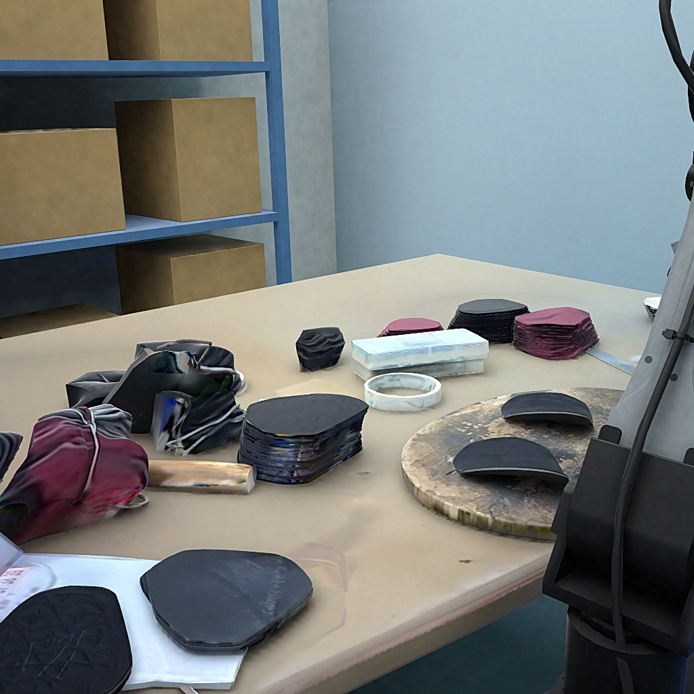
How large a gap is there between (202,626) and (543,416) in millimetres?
439

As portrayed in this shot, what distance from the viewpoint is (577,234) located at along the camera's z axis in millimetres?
2741

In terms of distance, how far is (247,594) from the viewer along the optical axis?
58.1cm

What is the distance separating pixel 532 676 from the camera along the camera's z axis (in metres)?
1.56

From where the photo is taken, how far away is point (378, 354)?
1027 mm

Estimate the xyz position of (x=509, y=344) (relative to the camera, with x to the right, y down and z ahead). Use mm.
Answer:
(232, -3, 1207)

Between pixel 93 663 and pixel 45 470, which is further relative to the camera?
pixel 45 470

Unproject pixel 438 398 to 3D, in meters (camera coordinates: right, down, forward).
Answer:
(0.106, 0.059, 0.980)

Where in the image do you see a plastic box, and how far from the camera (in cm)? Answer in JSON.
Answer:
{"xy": [459, 360], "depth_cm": 106.5}

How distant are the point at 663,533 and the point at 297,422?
1.375ft

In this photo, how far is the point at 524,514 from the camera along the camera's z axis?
0.68 meters

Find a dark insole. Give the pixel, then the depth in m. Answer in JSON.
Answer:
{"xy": [543, 463], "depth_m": 0.772}

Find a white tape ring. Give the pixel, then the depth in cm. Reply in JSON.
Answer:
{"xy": [399, 400], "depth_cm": 95.4}

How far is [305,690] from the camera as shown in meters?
0.52

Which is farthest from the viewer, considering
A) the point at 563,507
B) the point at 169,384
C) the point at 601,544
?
the point at 169,384

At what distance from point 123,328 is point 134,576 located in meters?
0.80

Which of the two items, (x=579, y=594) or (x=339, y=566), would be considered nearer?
(x=579, y=594)

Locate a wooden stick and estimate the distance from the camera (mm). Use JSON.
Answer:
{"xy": [177, 473], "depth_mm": 777}

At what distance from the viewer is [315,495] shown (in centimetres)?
76.1

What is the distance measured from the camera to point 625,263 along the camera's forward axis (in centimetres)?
261.6

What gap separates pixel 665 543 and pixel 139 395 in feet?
1.91
